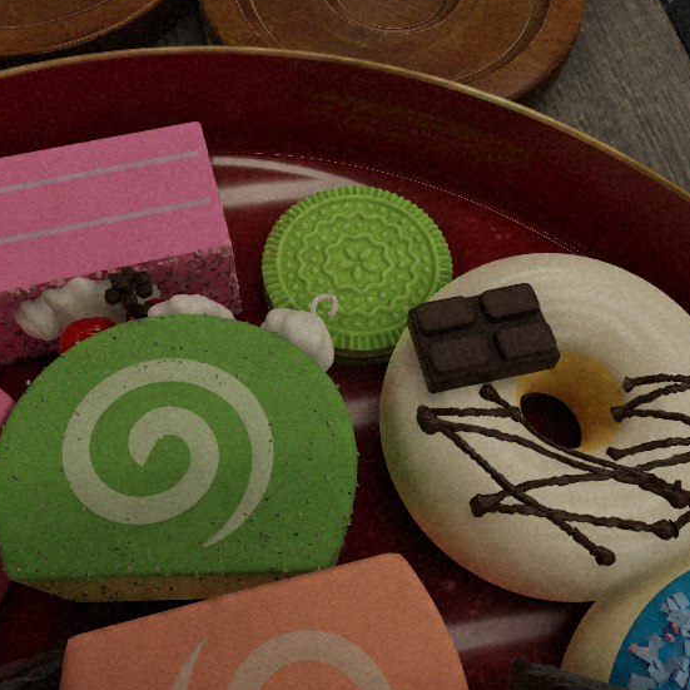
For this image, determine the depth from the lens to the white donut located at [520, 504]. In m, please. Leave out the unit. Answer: 0.123
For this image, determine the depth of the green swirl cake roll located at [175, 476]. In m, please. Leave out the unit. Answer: 0.117
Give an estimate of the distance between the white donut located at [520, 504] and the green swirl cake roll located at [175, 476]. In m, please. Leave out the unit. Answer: 0.058
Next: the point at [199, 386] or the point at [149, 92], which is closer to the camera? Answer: point at [199, 386]
